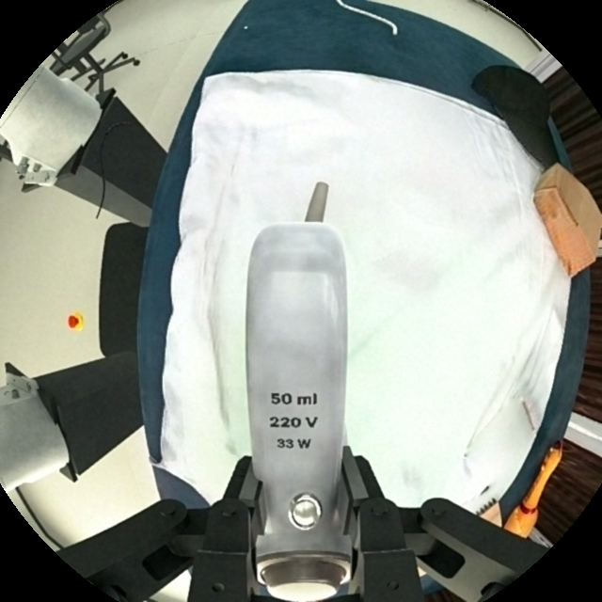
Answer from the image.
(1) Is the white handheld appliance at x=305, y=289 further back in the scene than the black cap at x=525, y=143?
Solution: no
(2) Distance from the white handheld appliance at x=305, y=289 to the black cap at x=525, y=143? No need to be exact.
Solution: They're about 17 inches apart.
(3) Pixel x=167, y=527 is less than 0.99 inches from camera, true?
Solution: no
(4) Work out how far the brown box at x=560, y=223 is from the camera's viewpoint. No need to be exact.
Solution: I'd say 7 inches.
